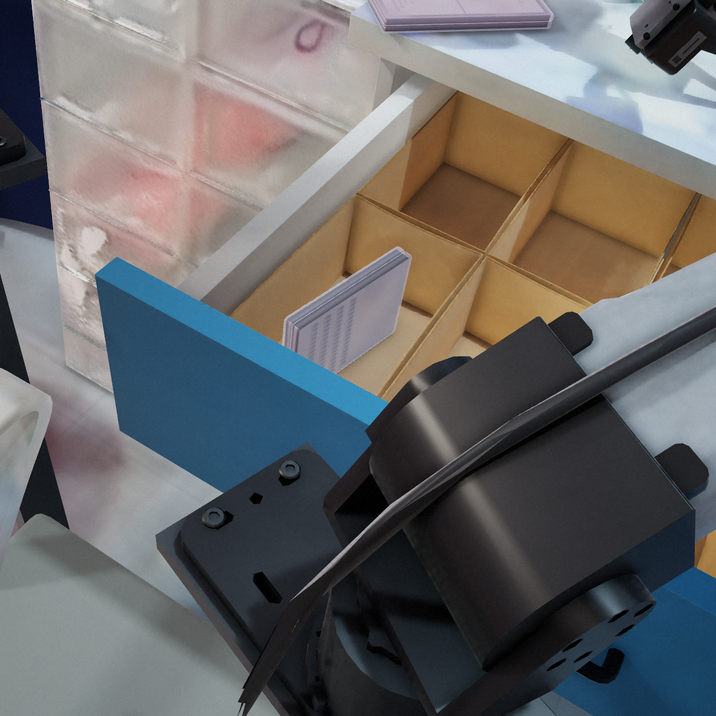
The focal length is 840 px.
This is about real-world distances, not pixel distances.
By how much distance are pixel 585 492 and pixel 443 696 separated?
7.6cm

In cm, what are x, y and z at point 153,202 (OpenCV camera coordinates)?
(-24.0, -18.2, 98.7)

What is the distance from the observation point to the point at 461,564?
21.8cm

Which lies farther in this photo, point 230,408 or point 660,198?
point 660,198

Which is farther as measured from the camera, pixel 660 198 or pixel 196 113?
pixel 196 113

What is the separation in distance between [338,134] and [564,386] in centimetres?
60.7

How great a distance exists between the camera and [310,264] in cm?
61.9

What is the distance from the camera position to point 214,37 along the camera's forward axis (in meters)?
0.790

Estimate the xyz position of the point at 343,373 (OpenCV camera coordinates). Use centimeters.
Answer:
(-1.1, 1.2, 62.1)

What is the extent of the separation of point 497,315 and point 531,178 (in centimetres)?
19.4

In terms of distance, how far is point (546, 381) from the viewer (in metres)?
0.224

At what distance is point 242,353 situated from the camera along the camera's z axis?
0.456 m

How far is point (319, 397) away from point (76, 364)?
99.0 cm

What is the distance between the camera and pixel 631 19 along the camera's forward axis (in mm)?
570

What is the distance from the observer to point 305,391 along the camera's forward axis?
445 millimetres

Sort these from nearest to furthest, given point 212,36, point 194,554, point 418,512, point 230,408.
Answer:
1. point 418,512
2. point 194,554
3. point 230,408
4. point 212,36

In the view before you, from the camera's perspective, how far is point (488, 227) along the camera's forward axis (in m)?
0.750
